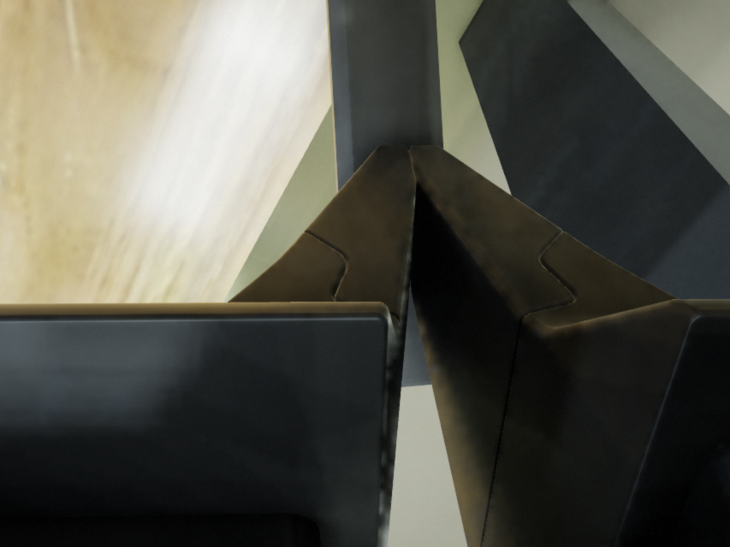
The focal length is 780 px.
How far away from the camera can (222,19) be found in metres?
0.179

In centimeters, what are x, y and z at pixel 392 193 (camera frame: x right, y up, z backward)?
(0.3, 0.9, -8.8)

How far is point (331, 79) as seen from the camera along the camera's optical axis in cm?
11.6

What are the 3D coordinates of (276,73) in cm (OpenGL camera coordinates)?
(-2.1, 4.8, -18.6)

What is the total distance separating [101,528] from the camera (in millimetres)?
45

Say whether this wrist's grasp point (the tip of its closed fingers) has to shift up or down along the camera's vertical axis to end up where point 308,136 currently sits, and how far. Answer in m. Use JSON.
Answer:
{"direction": "up", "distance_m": 0.021}

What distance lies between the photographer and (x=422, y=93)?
11.7cm

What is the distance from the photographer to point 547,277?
0.226ft

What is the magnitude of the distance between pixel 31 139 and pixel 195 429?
17.6cm

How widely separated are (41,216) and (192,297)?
0.045 meters

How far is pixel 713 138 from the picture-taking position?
1.666ft

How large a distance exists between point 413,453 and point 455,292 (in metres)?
1.434

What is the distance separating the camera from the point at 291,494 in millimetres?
45

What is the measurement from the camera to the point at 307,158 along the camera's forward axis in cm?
114.3

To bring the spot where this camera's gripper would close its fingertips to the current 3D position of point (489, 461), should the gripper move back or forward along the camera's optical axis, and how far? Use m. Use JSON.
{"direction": "back", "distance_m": 0.037}

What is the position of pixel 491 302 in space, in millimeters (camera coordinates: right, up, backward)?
(12, -3, -70)

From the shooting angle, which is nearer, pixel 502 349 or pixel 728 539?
pixel 728 539

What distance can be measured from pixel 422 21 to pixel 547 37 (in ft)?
2.222

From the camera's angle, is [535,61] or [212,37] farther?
[535,61]

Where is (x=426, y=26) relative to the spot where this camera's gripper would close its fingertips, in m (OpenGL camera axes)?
(0.004, 0.024, -0.004)

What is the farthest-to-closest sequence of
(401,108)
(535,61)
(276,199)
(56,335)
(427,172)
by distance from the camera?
(535,61), (276,199), (401,108), (427,172), (56,335)

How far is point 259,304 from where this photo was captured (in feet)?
0.128

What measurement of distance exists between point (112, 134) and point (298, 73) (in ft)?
0.163

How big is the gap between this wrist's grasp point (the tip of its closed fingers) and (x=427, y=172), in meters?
0.017

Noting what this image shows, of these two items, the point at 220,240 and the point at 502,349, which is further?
the point at 220,240

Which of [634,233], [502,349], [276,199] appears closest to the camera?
[502,349]

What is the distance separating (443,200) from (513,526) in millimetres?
36
